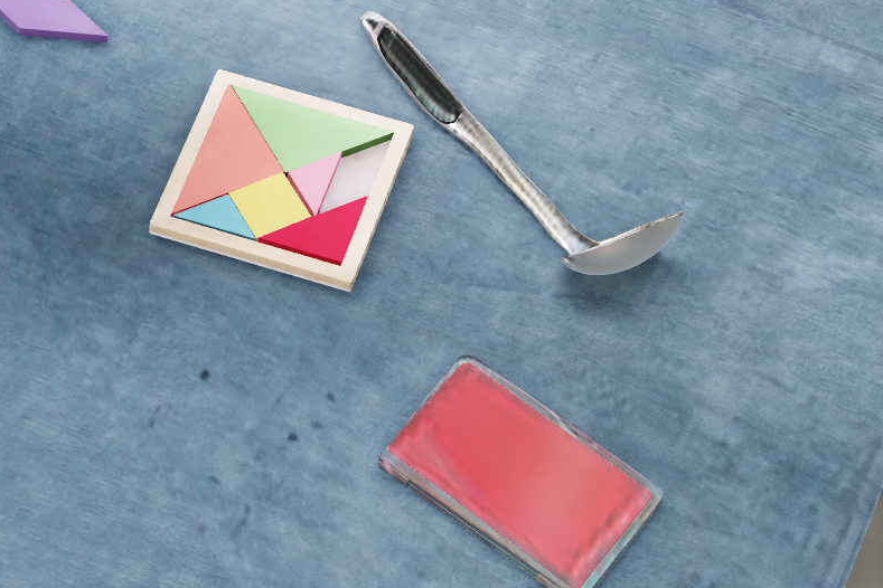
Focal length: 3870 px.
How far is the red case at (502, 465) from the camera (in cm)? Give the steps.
Physical size ≈ 13.6 cm
Edge pixels: (419, 405), (624, 553)
Size in the image = √((624 - 419)² + (553 - 405)²) = 253 px
Depth = focal length × physical size / size in the image = 3870 × 13.6 / 253 = 208.0 cm
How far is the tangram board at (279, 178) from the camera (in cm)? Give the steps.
Physical size ≈ 11.6 cm
Edge pixels: (182, 150), (383, 209)
Size in the image = √((383 - 182)² + (209 - 150)²) = 209 px
Depth = focal length × physical size / size in the image = 3870 × 11.6 / 209 = 214.8 cm
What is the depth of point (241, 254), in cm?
209.7
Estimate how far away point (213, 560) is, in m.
1.982
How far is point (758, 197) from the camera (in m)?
2.152
